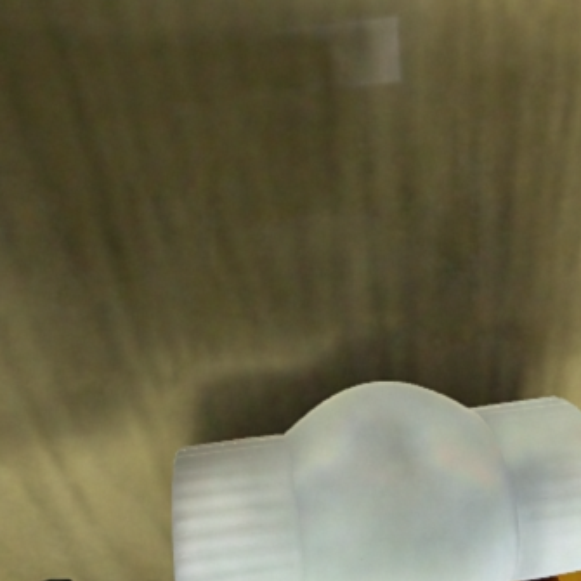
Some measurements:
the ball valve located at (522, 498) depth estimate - 3.8 inches
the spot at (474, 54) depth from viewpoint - 3.8 inches
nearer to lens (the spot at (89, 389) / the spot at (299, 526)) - the spot at (299, 526)
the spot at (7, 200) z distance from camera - 4.0 inches
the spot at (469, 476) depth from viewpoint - 3.7 inches
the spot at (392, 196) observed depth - 4.2 inches
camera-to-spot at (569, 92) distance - 4.0 inches
